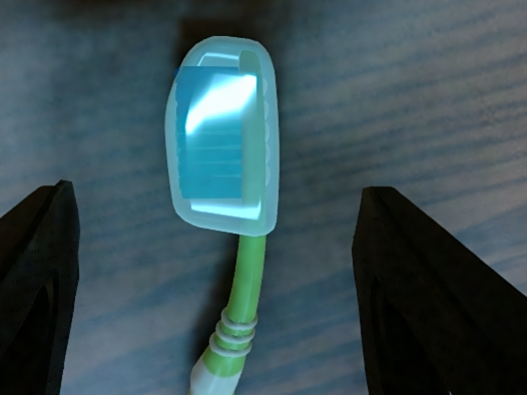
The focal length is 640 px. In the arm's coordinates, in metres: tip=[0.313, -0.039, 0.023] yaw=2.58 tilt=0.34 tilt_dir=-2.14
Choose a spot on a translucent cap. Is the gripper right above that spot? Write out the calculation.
Translucent cap: pixel (225, 176)
Where the gripper would land: (215, 161)
Error right in the picture ≈ 0.002 m
Error up in the picture ≈ -0.003 m
Picture right, in the arm's axes = (cos(yaw), sin(yaw)) = (cos(2.58), sin(2.58)) = (-0.846, 0.533)
Picture up, in the arm's axes = (-sin(yaw), cos(yaw)) = (-0.533, -0.846)
Move = error right * picture right + error up * picture up = 0.002 * (-0.846, 0.533) + (-0.003) * (-0.533, -0.846) = (0.000, 0.004) m
New position = tip + move = (0.313, -0.039) + (0.000, 0.004) = (0.313, -0.035) m
Distance to move = sqrt(0.000^2 + 0.004^2) = 0.004 m
Lined up (within 0.02 m)? 0.004 < 0.02, so yes
